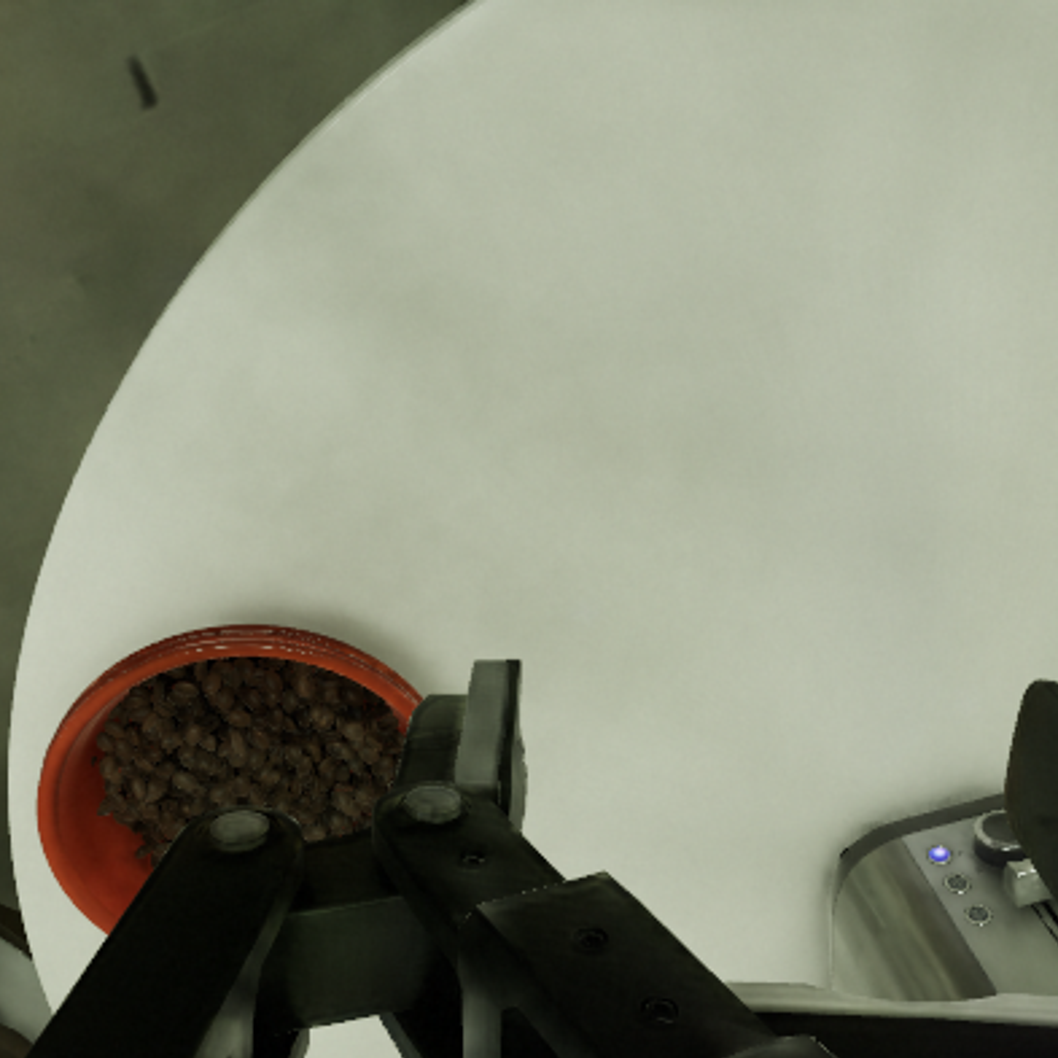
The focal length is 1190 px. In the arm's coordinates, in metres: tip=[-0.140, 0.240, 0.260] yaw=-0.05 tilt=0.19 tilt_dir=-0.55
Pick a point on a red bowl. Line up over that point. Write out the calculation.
Red bowl: pixel (65, 773)
Going straight down, the gripper lands at: (492, 265)
Error right in the image ≈ -0.168 m
Error up in the image ≈ -0.179 m
Image right, in the arm's axes = (cos(yaw), sin(yaw)) = (cos(-0.05), sin(-0.05)) = (0.999, -0.050)
Image up, in the arm's axes = (-sin(yaw), cos(yaw)) = (0.050, 0.999)
Move = error right × image right + error up × image up = -0.168 × (0.999, -0.050) + (-0.179) × (0.050, 0.999) = (-0.177, -0.170) m
Target = tip + move = (-0.140, 0.240) + (-0.177, -0.170) = (-0.317, 0.070) m
Distance to move = √((-0.177)² + (-0.170)²) = 0.245 m
Lined up to begin with (within 0.02 m)? 0.245 ≥ 0.02, so no
